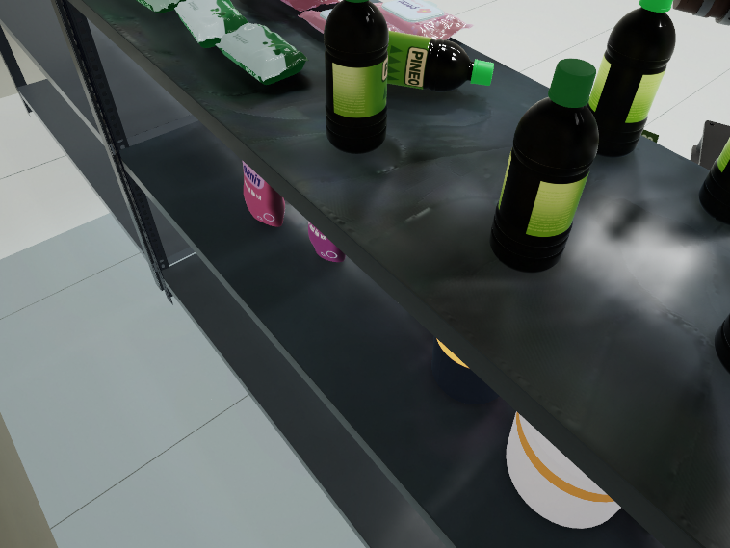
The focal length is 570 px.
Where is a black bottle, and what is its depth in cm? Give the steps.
Pixel: (626, 117)
Edges: (598, 70), (656, 93)
Span in the image = √((656 − 598)² + (93 − 70)²) = 62 px
Physical span ≈ 6.5 cm
Distance = focal length × physical span / span in the image = 570 × 6.5 / 62 = 59.8 cm
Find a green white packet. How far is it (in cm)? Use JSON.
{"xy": [287, 62], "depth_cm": 73.0}
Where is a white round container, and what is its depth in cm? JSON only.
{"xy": [536, 481], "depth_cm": 68.0}
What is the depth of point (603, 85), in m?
0.610
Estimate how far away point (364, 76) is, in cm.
56.8
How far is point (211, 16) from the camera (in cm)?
79.7
